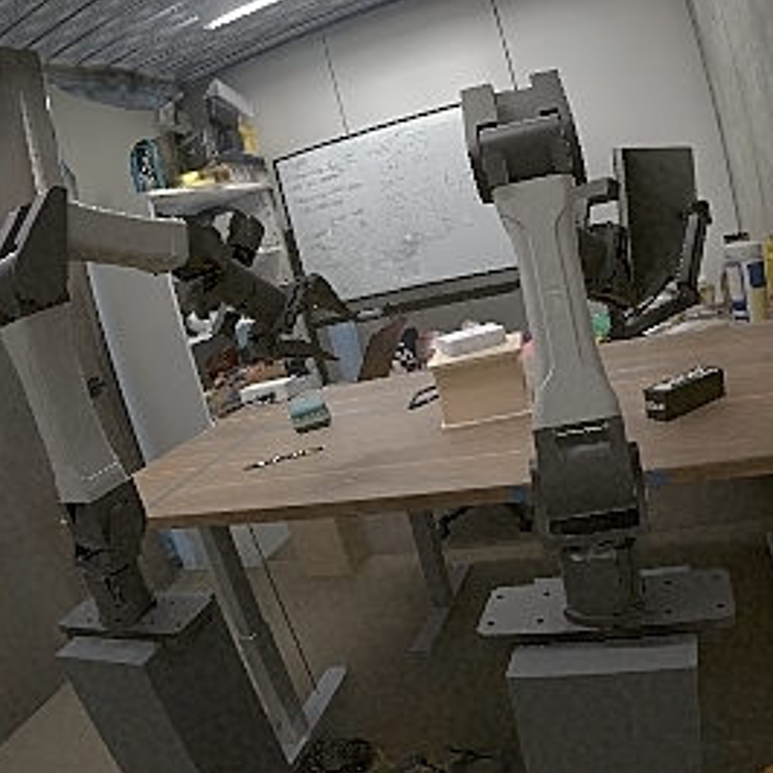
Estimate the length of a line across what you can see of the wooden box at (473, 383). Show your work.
Real span ≈ 13.8 cm
Edges: (438, 390), (525, 374)
Span in pixels = √((525 − 438)² + (390 − 374)²) = 88 px
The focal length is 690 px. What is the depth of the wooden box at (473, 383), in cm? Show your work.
Depth = focal length × real span ÷ span in pixels = 690 × 13.8 ÷ 88 = 108.2 cm
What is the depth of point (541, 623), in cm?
51.2
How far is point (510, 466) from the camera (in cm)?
88.6
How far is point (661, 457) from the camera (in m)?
0.790
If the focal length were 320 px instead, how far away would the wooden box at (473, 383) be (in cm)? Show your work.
Depth = focal length × real span ÷ span in pixels = 320 × 13.8 ÷ 88 = 50.2 cm
